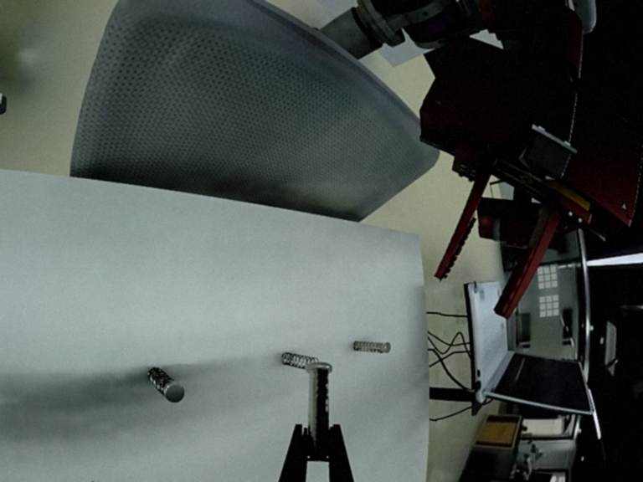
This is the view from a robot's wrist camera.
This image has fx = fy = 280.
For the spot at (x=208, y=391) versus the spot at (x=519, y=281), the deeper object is the spot at (x=208, y=391).
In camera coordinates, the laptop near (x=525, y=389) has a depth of 17 in.
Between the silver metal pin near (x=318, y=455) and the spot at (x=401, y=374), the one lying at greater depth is the spot at (x=401, y=374).
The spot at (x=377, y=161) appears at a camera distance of 15 in.
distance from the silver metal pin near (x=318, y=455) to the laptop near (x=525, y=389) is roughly 22 in
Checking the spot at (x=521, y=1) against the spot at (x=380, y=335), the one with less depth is the spot at (x=521, y=1).
